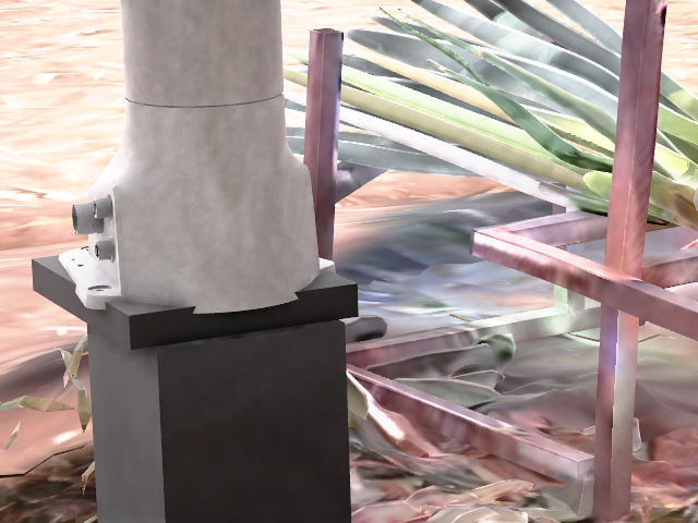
Operator: What's the camera depth reading for the rack located at (621, 280)? A rough figure will do. Answer in a sentence.
Robot: From where the picture was taken, the rack located at (621, 280) is about 2.0 m away.
Operator: What's the camera depth reading for the green onion located at (537, 128)? A rough figure will do. Answer in a sentence.
Robot: From where the picture was taken, the green onion located at (537, 128) is about 2.1 m away.
Operator: What's the camera depth reading for pixel (682, 121)? A rough figure will do. Answer in a sentence.
Robot: From where the picture was taken, pixel (682, 121) is about 2.2 m away.
Operator: What's the camera depth reading for pixel (159, 442)? A rough figure will do. Answer in a sentence.
Robot: From where the picture was taken, pixel (159, 442) is about 1.8 m away.
Operator: What's the camera depth reading for pixel (249, 15)? A rough figure will do. Answer in a sentence.
Robot: From where the picture was taken, pixel (249, 15) is about 1.8 m away.
Operator: What's the camera depth reading for pixel (240, 360)? A rough figure will do. Answer in a sentence.
Robot: From where the picture was taken, pixel (240, 360) is about 1.8 m away.
Operator: Any idea how far pixel (240, 360) is from the green onion located at (537, 128)? A rough figure will do. Answer in a sentence.
Robot: The real-world distance between pixel (240, 360) and the green onion located at (537, 128) is approximately 0.4 m.
